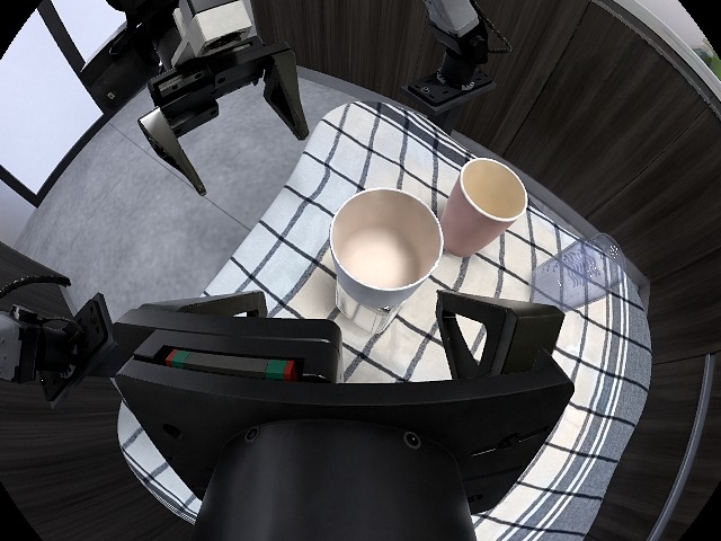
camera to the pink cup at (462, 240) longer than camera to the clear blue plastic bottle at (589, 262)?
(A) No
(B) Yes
(B) Yes
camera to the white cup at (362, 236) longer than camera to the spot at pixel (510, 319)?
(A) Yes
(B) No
(A) Yes
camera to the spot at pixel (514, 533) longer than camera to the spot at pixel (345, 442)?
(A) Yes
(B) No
(A) Yes
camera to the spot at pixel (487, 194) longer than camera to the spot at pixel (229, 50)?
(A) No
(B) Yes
(B) Yes
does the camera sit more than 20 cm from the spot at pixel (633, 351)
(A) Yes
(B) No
(A) Yes
